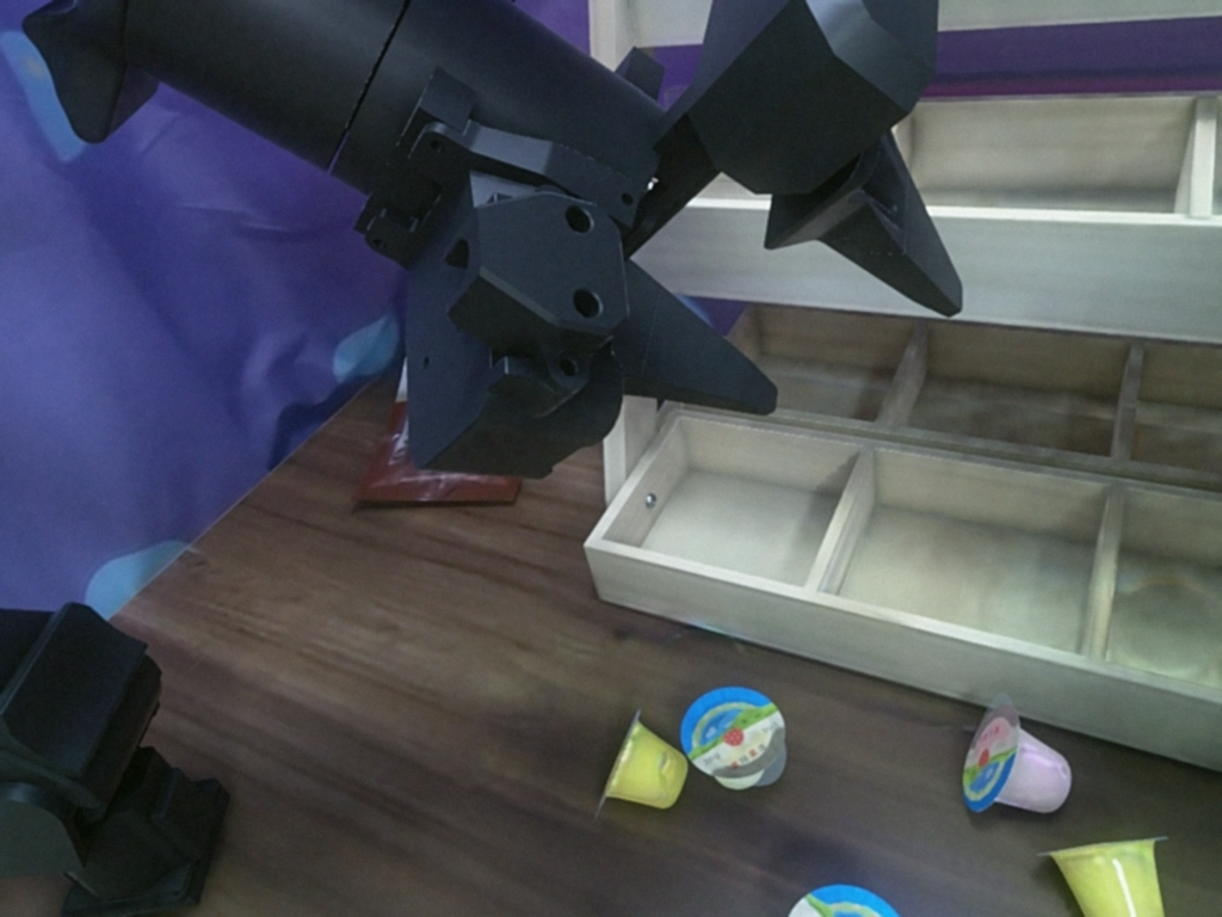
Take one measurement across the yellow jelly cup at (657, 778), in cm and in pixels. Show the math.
Real size ≈ 3.4 cm
Edge pixels: (615, 762), (681, 788)
Size in pixels = √((681 − 615)² + (788 − 762)²) = 71 px
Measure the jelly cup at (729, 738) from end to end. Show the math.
Real size ≈ 4.9 cm
Edge pixels: (681, 738), (784, 738)
Size in pixels = 784 − 681 = 103 px
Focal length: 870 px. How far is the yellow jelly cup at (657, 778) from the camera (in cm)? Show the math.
Distance from the camera = focal length × real size / size in pixels = 870 × 3.4 / 71 = 41.7 cm
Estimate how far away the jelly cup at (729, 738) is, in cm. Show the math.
Distance from the camera = focal length × real size / size in pixels = 870 × 4.9 / 103 = 41.4 cm
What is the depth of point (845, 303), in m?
0.401
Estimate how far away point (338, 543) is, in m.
0.627
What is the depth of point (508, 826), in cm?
43.6
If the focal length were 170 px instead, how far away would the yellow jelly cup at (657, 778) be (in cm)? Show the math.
Distance from the camera = focal length × real size / size in pixels = 170 × 3.4 / 71 = 8.1 cm
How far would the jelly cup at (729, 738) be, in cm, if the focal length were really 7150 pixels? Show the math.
Distance from the camera = focal length × real size / size in pixels = 7150 × 4.9 / 103 = 340.1 cm
